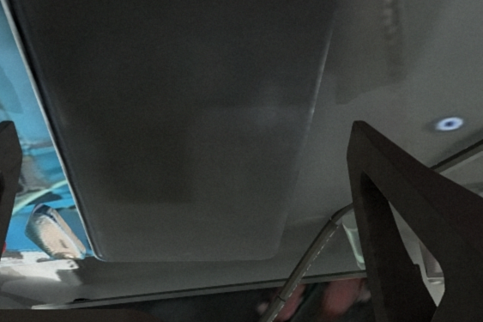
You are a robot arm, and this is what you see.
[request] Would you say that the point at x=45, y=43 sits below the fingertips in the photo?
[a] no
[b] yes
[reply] [a] no
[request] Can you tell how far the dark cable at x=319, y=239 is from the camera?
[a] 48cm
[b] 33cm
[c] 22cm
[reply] [c] 22cm
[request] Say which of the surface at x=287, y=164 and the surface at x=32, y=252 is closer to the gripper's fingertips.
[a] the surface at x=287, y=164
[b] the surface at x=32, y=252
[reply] [a] the surface at x=287, y=164
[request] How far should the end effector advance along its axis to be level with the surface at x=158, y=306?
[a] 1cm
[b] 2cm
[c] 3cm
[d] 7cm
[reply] [c] 3cm
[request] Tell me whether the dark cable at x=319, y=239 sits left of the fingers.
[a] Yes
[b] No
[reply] [b] No
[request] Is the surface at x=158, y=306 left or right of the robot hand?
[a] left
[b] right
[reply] [a] left
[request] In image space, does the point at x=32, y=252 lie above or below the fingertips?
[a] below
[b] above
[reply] [a] below
